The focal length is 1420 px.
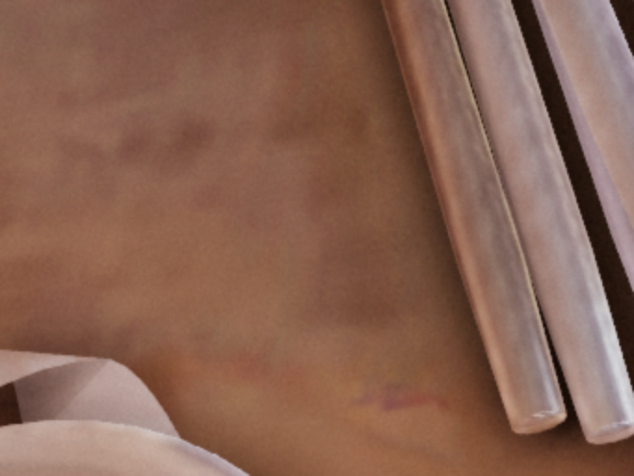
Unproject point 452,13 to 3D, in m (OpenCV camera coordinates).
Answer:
(0.024, -0.040, 0.254)

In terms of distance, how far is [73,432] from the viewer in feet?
0.68

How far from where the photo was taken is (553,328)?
0.22 m

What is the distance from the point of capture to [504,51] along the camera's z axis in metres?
0.24

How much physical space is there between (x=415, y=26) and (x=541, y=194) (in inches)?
1.63

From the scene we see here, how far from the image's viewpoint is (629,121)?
0.22 m

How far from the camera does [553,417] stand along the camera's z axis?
217 millimetres

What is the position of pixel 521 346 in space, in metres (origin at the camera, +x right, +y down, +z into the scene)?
(0.032, 0.017, 0.218)

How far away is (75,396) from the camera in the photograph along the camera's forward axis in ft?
0.76

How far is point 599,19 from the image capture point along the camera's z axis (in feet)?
0.76

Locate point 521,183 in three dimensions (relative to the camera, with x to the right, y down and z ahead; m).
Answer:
(0.033, -0.009, 0.231)

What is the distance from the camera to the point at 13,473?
8.08 inches

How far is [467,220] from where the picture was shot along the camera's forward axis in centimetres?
23.0
